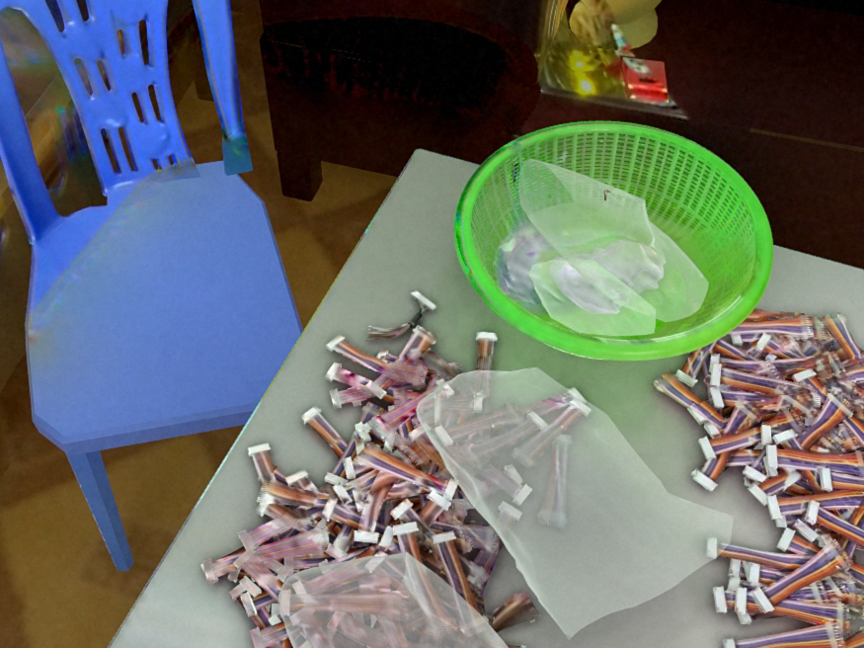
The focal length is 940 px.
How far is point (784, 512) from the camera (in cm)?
86.1
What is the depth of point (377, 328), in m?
1.022
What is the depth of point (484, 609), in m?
0.815
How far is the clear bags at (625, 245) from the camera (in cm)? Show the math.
Real size ≈ 23.5 cm
Edge pixels: (519, 183), (705, 293)
Size in the image = sqrt((705 - 519)^2 + (293 - 183)^2) = 216 px
Distance = focal length * real size / size in the image = 940 * 23.5 / 216 = 102.3 cm
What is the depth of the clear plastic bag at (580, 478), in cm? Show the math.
Real size ≈ 25.7 cm
Edge pixels: (506, 371), (660, 593)
Size in the image = sqrt((660 - 506)^2 + (593 - 371)^2) = 270 px
Distance = focal length * real size / size in the image = 940 * 25.7 / 270 = 89.5 cm
